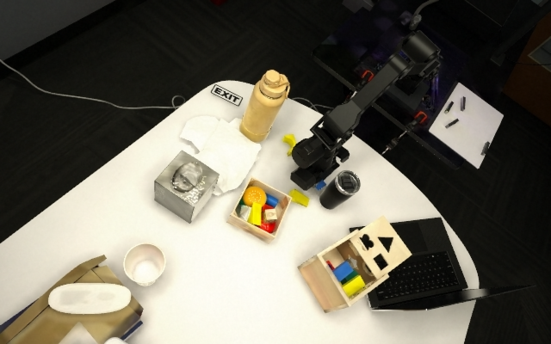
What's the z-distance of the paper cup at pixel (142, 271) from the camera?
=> 89.2 cm
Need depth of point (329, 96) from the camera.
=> 228.4 cm
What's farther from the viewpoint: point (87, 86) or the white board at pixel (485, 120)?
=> point (87, 86)
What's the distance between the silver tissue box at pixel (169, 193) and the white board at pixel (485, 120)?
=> 107.5 cm
